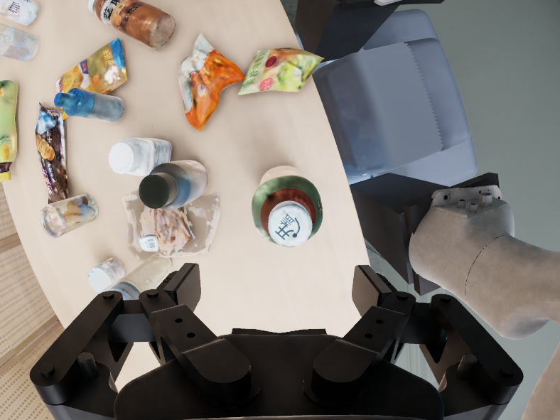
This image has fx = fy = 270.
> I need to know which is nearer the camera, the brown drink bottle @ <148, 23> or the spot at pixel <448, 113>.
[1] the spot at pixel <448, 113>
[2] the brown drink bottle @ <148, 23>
[2]
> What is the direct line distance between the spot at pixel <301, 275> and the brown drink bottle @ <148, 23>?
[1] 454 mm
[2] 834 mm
[1]
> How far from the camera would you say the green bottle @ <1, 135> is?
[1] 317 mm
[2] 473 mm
[1]
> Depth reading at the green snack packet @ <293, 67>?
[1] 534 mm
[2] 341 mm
[2]
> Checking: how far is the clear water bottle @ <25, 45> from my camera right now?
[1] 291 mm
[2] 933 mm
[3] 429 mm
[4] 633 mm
[1]
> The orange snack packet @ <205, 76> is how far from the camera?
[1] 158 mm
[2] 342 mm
[2]
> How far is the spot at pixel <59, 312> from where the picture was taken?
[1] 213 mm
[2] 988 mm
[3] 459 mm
[3]
